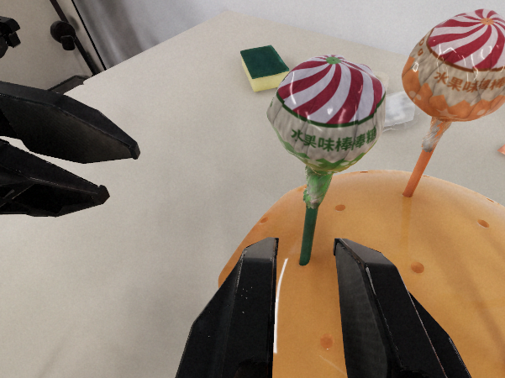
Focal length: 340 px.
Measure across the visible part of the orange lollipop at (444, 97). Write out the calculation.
True span ~ 2.2 cm
Edge pixels: (407, 60), (468, 120)
Span in the image = sqrt((468 - 407)**2 + (120 - 60)**2) = 86 px
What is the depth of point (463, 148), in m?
0.469
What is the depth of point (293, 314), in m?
0.117
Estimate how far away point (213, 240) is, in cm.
40.6
